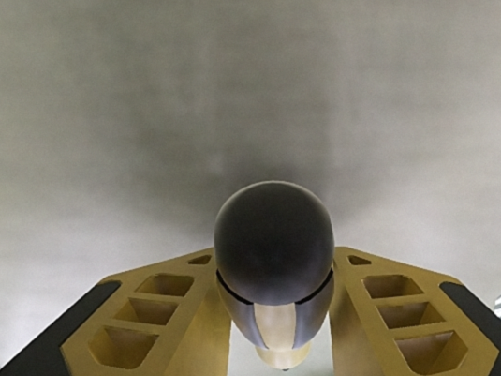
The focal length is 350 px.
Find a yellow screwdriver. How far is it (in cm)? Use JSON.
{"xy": [265, 298], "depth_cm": 5.8}
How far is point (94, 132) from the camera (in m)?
0.07
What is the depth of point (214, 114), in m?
0.07
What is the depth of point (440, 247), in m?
0.12
